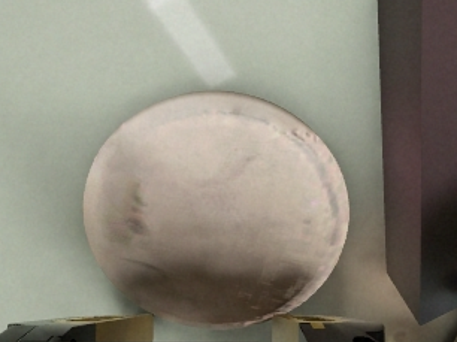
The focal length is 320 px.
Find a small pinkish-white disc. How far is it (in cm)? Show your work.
Position in the image: (179, 194)
Edges: (84, 210), (349, 210)
Size in pixels = 349 - 84 = 265 px
Actual size: about 11.0 cm
Depth = focal length * actual size / size in pixels = 320 * 11.0 / 265 = 13.3 cm
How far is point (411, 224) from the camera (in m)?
0.121
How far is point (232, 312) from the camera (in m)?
0.146
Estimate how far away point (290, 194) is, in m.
0.128
